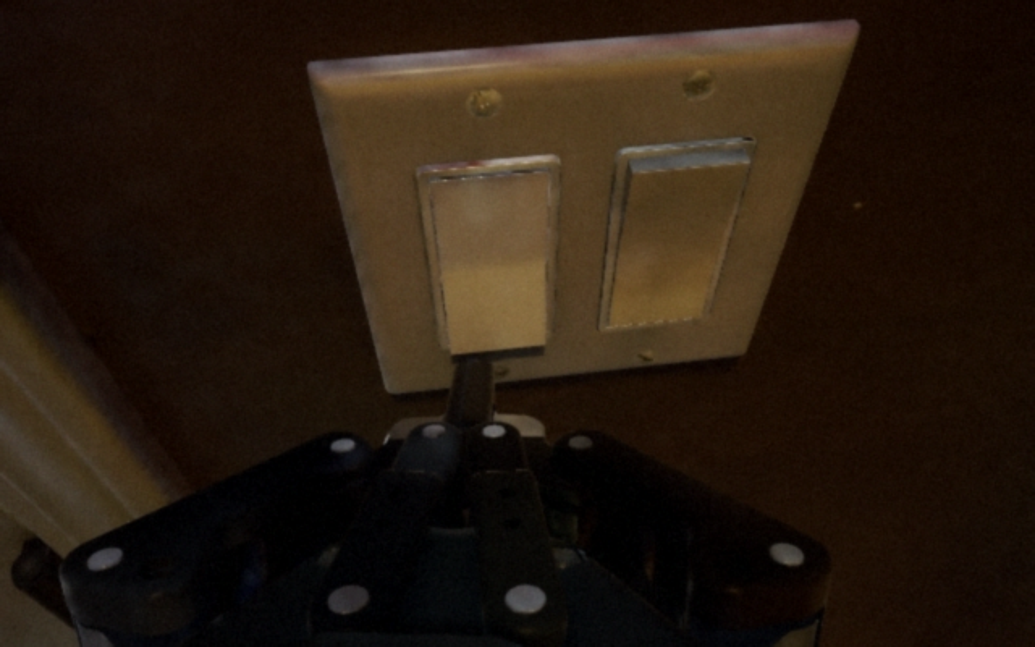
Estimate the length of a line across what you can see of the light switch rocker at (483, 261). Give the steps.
Actual span ≈ 2.7 cm
Edges: (440, 266), (546, 256)
Span in pixels = √((546 − 440)² + (266 − 256)²) = 106 px
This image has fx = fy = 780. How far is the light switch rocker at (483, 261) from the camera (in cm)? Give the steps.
Distance = focal length × actual span ÷ span in pixels = 780 × 2.7 ÷ 106 = 19.9 cm
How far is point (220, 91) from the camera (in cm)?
16.1
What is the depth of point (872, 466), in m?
0.338
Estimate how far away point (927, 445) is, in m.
0.329
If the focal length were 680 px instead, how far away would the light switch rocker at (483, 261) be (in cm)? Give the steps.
Distance = focal length × actual span ÷ span in pixels = 680 × 2.7 ÷ 106 = 17.3 cm
